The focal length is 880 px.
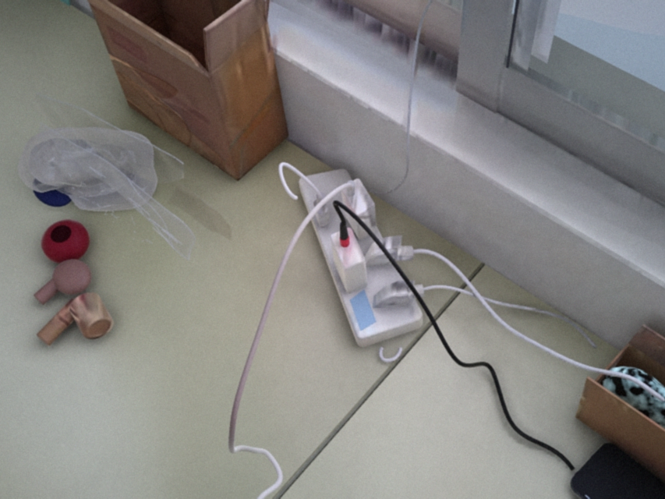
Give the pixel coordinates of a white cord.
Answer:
(475, 291)

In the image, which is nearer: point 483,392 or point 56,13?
point 483,392

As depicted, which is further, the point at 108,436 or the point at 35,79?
the point at 35,79

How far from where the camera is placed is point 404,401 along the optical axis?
84.9cm

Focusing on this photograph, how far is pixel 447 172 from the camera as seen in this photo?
84.9cm

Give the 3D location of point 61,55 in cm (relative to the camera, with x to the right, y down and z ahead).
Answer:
(-34.9, -25.0, 113.9)

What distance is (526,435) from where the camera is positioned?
0.811 m

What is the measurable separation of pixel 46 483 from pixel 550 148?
56.9cm

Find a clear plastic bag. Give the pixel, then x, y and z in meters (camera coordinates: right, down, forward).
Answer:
(66, 154), at (-0.288, -0.103, 0.958)

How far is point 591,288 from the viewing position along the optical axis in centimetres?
81.9

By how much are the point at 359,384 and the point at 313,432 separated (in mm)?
64

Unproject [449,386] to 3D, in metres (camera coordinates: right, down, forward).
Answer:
(0.113, 0.133, 0.853)

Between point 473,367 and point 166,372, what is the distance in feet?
1.003

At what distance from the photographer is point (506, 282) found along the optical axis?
0.909 m

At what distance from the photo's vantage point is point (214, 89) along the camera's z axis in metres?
0.861

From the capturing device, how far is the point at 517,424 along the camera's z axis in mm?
827

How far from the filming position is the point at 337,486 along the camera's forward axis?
0.810m

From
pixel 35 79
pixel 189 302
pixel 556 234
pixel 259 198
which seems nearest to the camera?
pixel 556 234

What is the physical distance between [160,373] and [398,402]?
24.1 cm
